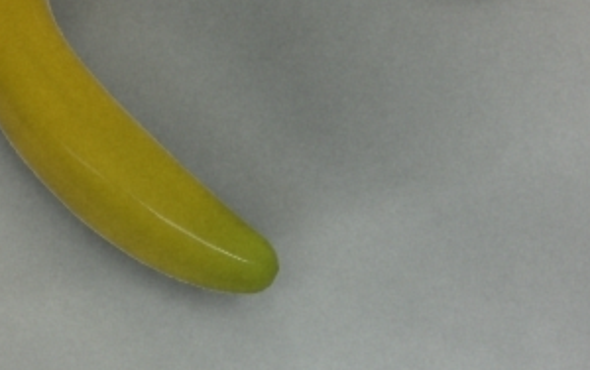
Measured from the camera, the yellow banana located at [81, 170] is thirty-nine centimetres away.
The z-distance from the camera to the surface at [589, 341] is forty-five centimetres.
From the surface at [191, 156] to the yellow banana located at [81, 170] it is six centimetres.
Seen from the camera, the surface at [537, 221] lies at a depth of forty-six centimetres.
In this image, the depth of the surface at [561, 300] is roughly forty-five centimetres.
